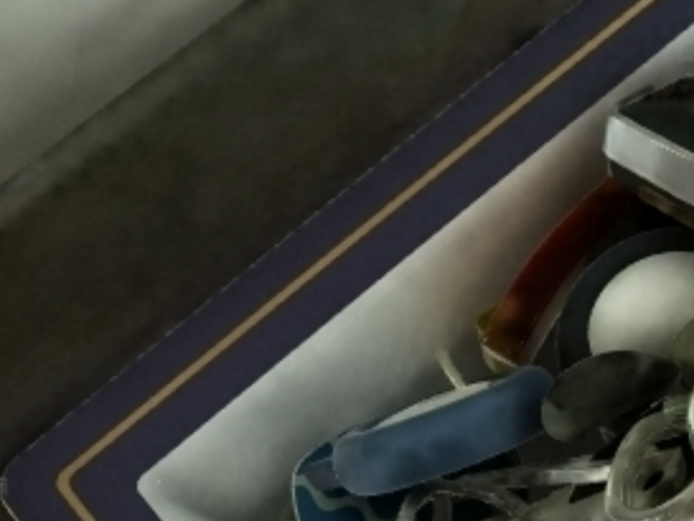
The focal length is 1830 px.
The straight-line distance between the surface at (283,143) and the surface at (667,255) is 3.5 inches.
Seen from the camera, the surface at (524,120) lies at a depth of 12.1 inches.
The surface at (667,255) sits 11.4 inches from the camera.
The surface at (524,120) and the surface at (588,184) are 0.6 inches apart.
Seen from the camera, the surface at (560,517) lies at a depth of 10.4 inches.
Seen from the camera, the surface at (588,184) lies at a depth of 12.2 inches.
